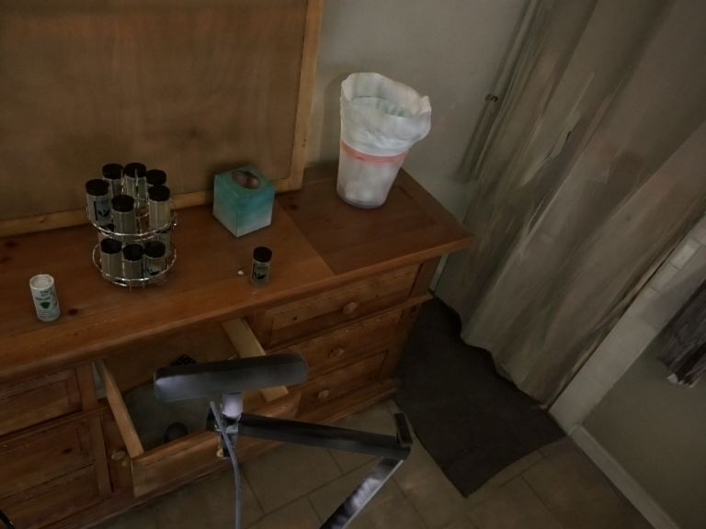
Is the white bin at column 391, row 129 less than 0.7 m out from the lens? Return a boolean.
False
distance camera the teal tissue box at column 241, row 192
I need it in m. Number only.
1.38
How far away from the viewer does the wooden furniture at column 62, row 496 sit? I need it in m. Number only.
1.46
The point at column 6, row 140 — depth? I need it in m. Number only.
1.16
